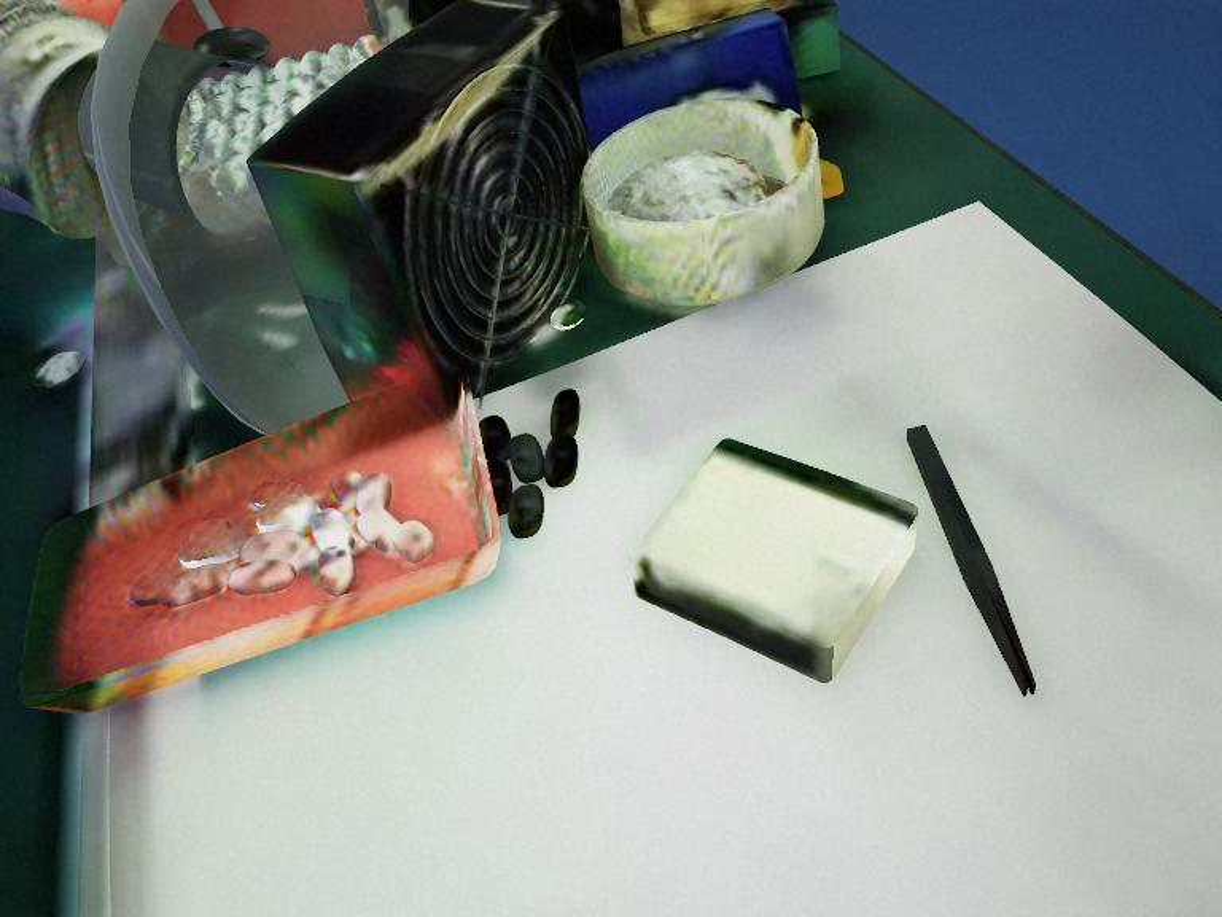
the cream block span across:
6.5 centimeters
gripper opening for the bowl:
8.7 centimeters
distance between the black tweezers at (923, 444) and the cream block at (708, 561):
7.9 centimeters
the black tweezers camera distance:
31.6 centimeters
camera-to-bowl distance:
36.6 centimeters
